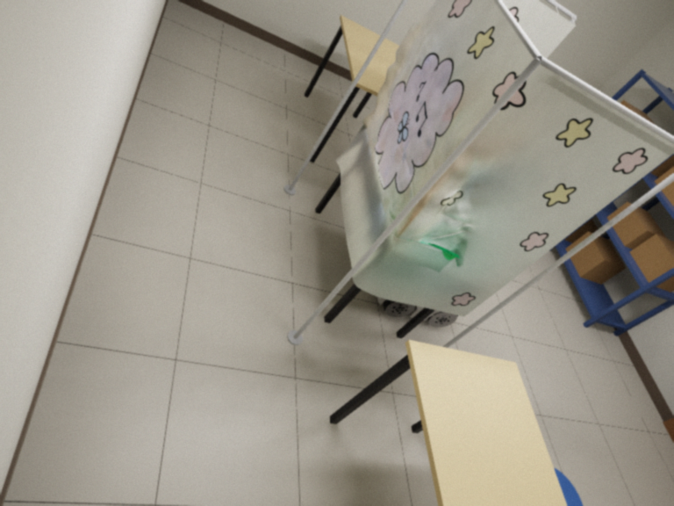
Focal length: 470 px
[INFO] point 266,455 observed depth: 2.10 m
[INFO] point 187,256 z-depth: 2.55 m
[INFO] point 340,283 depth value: 2.21 m
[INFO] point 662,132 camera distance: 1.68 m
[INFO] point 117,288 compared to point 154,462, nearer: point 154,462
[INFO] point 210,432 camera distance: 2.04 m
